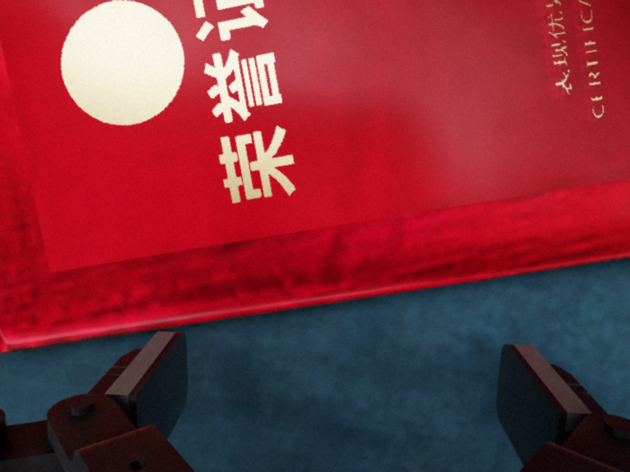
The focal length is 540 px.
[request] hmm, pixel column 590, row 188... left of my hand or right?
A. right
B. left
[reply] A
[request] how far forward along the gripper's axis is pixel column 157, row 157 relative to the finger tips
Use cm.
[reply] 1.4 centimeters
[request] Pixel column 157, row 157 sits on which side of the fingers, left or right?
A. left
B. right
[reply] A
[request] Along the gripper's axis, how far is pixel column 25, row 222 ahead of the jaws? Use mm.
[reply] 12 millimeters
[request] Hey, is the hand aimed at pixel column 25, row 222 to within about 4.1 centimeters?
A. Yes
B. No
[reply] B
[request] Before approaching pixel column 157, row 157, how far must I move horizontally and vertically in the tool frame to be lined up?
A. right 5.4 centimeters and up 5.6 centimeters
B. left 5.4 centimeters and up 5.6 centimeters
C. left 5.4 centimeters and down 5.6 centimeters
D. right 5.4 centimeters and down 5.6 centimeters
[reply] B
